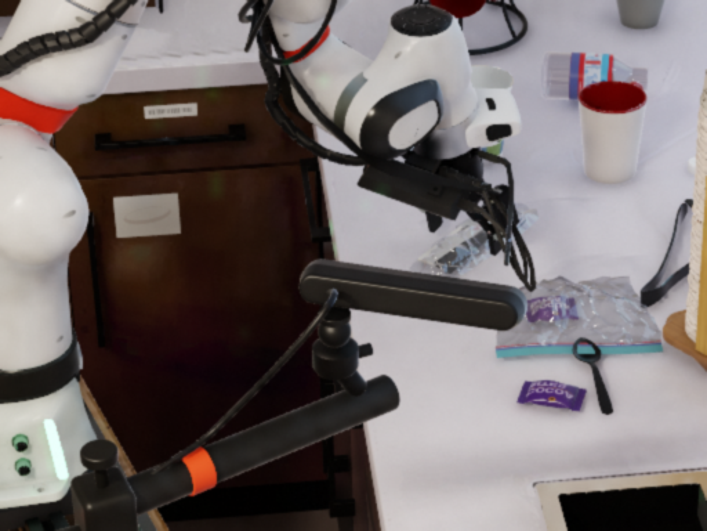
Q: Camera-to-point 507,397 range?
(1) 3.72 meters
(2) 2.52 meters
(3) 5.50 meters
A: 2
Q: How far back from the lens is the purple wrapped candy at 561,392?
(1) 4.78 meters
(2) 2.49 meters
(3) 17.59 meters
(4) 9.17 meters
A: 2
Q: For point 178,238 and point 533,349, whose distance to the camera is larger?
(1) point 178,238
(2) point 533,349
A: 1
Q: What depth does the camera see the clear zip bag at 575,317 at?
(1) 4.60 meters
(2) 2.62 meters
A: 2
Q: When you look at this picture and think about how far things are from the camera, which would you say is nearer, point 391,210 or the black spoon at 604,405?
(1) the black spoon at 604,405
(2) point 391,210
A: 1
